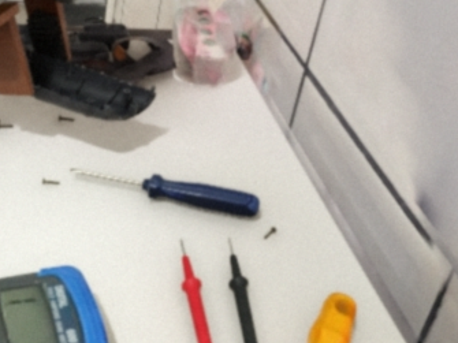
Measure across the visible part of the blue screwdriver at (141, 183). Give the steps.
True size ≈ 13.5 cm
Opposite edges: (71, 169), (259, 207)
Size in pixels = √((259 − 71)² + (207 − 169)²) = 192 px
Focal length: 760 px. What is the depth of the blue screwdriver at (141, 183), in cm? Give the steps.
Depth = focal length × true size / size in pixels = 760 × 13.5 / 192 = 53.4 cm
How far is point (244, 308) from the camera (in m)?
0.45
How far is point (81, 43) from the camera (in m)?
0.68
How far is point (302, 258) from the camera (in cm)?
50.8
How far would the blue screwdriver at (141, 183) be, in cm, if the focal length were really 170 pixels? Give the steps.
Depth = focal length × true size / size in pixels = 170 × 13.5 / 192 = 12.0 cm
